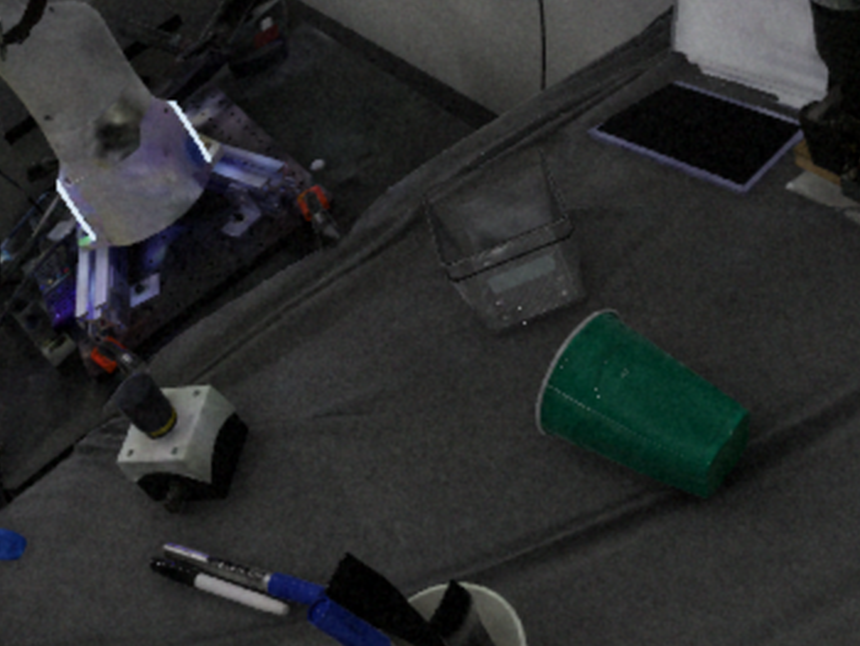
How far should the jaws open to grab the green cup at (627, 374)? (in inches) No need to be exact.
3

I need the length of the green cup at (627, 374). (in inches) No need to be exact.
5

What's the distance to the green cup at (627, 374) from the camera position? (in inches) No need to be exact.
25

